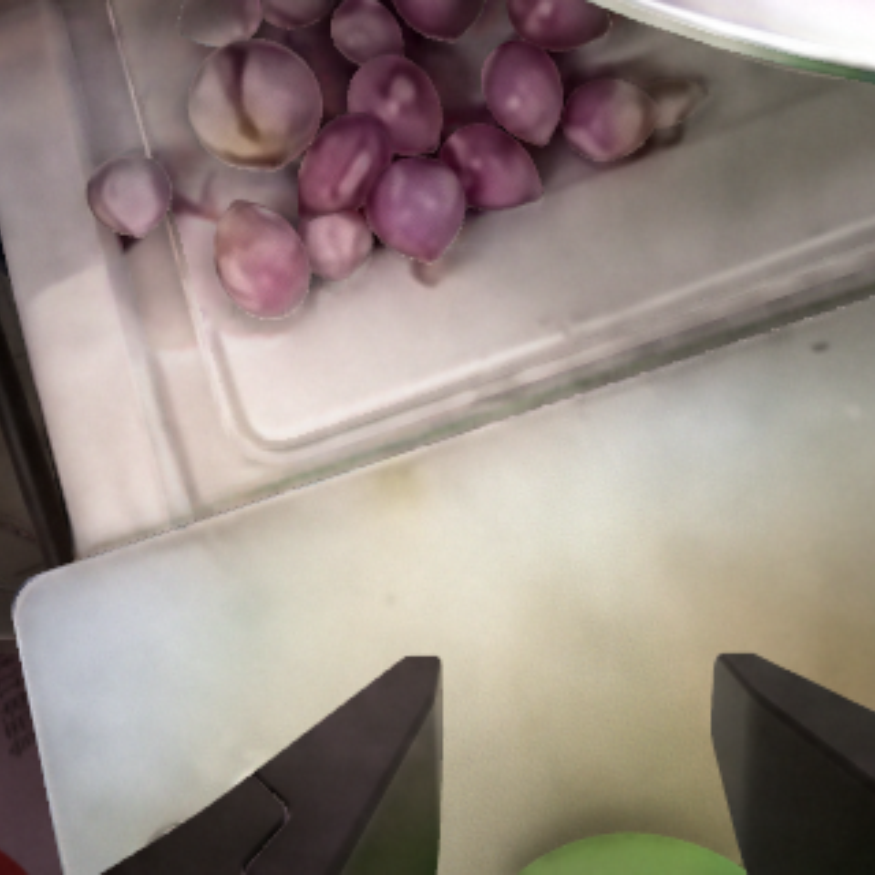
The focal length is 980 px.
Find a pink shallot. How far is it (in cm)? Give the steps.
Location: (252, 283)
Endpoints: (261, 205), (261, 319)
Apparent size = 319 - 205 = 114 px
Real size ≈ 2.9 cm
Depth = focal length × real size / apparent size = 980 × 2.9 / 114 = 24.9 cm
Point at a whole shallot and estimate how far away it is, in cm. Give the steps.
Location: (241, 121)
Endpoints: (188, 105), (322, 105)
Apparent size = 322 - 188 = 134 px
Real size ≈ 3.4 cm
Depth = focal length × real size / apparent size = 980 × 3.4 / 134 = 24.9 cm
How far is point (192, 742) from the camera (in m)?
0.23
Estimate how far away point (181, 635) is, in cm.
23.3
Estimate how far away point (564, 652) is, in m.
0.23
